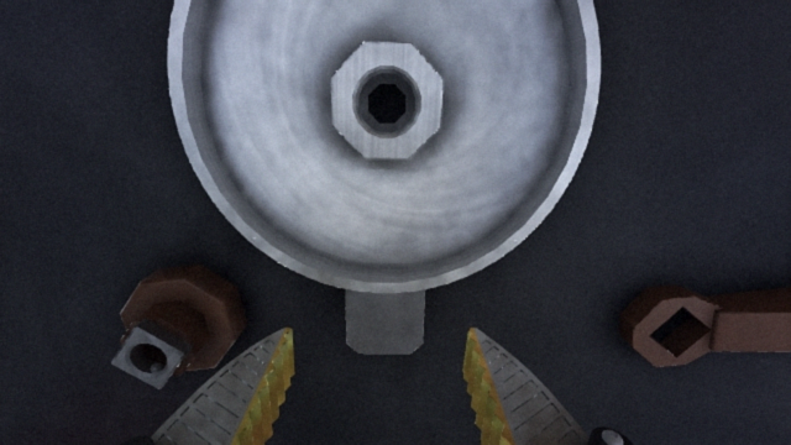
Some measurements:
Comparing the handle near column 745, row 324 with the knob near column 197, row 324, the fingertips are nearer to the knob.
Getting the TCP in line with point column 414, row 427 takes 15 millimeters right and 76 millimeters down.
To line up on point column 708, row 148, the camera view shows the gripper should go up.
The left/right displacement of point column 708, row 148 relative to the tool tip is 122 millimeters right.
Depth aside, aligning with point column 204, row 57 needs a move of 49 millimeters left and 81 millimeters up.
The approach-axis offset between the TCP and point column 204, row 57 is 25 millimeters.
